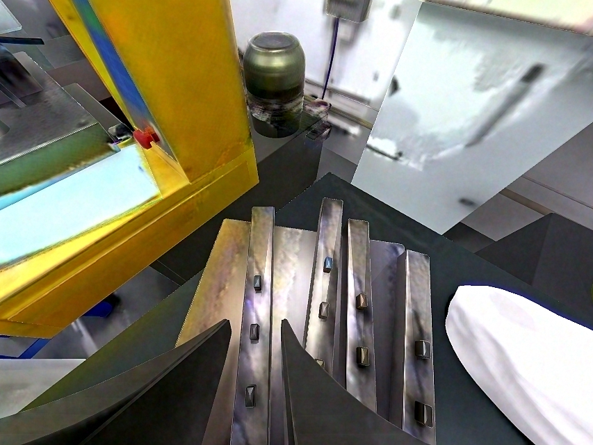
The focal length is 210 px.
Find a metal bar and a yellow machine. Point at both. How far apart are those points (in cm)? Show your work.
Metal bar: pixel (252, 373), depth: about 11.2 cm
Yellow machine: pixel (206, 121), depth: about 34.4 cm
Gap in the image plane: about 27.1 cm
Depth gap = 34.4 - 11.2 = 23.2 cm
Distance = sqrt(gap in the image plane^2 + depth gap^2) = sqrt(27.1^2 + 23.2^2) = 35.7 cm
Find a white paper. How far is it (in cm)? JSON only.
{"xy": [98, 183], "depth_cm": 39.5}
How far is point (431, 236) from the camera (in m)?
0.299
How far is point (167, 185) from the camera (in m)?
0.399
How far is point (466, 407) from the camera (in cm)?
20.1
